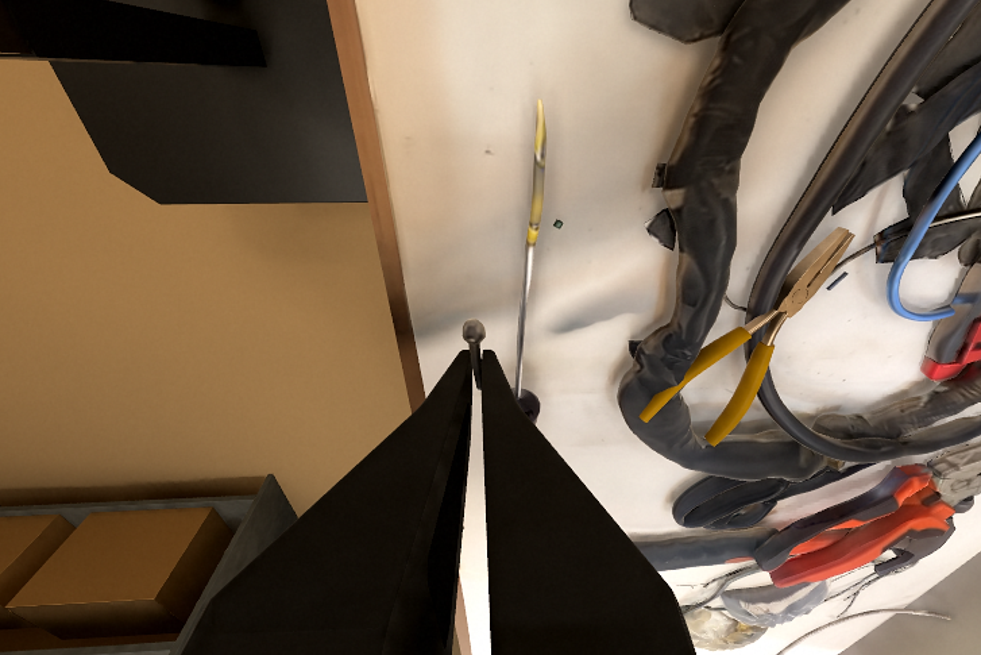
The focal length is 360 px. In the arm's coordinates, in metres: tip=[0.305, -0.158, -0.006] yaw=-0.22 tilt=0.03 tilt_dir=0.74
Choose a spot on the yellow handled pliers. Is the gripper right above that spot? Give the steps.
Yellow handled pliers: at (822, 268)
Where the gripper would land: (481, 265)
Gap right in the image ≈ 0.157 m
Gap up in the image ≈ 0.002 m
Image right, in the arm's axes = (cos(yaw), sin(yaw)) = (cos(-0.22), sin(-0.22)) = (0.976, -0.218)
Image up, in the arm's axes = (-sin(yaw), cos(yaw)) = (0.218, 0.976)
Move = gap right × image right + gap up × image up = 0.157 × (0.976, -0.218) + 0.002 × (0.218, 0.976) = (0.154, -0.032) m
Goal = tip + move = (0.305, -0.158) + (0.154, -0.032) = (0.459, -0.190) m
Length of the move = √(0.154² + (-0.032)²) = 0.157 m
Lined up (within 0.02 m)? 0.157 ≥ 0.02, so no
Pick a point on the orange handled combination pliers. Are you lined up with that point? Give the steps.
Orange handled combination pliers: at (895, 511)
Where the gripper would land: (481, 265)
Gap right in the image ≈ 0.295 m
Gap up in the image ≈ -0.193 m
Image right, in the arm's axes = (cos(yaw), sin(yaw)) = (cos(-0.22), sin(-0.22)) = (0.976, -0.218)
Image up, in the arm's axes = (-sin(yaw), cos(yaw)) = (0.218, 0.976)
Move = gap right × image right + gap up × image up = 0.295 × (0.976, -0.218) + (-0.193) × (0.218, 0.976) = (0.246, -0.253) m
Goal = tip + move = (0.305, -0.158) + (0.246, -0.253) = (0.551, -0.411) m
Length of the move = √(0.246² + (-0.253)²) = 0.353 m
Lined up (within 0.02 m)? 0.353 ≥ 0.02, so no
